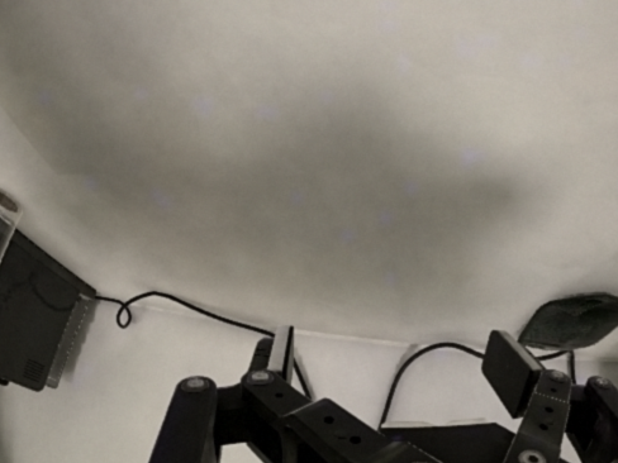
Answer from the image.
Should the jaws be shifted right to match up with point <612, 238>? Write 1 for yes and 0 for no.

1

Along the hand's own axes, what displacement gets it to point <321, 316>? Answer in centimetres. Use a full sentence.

Using the gripper's own axes, the move from the fingertips to point <321, 316> is 2.6 cm to the left, 13.3 cm down and 31.7 cm forward.

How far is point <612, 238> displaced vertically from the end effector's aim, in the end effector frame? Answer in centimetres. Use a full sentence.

Aligning the fingers with point <612, 238>, as seen in the wrist camera, takes a vertical move of 3.4 cm up.

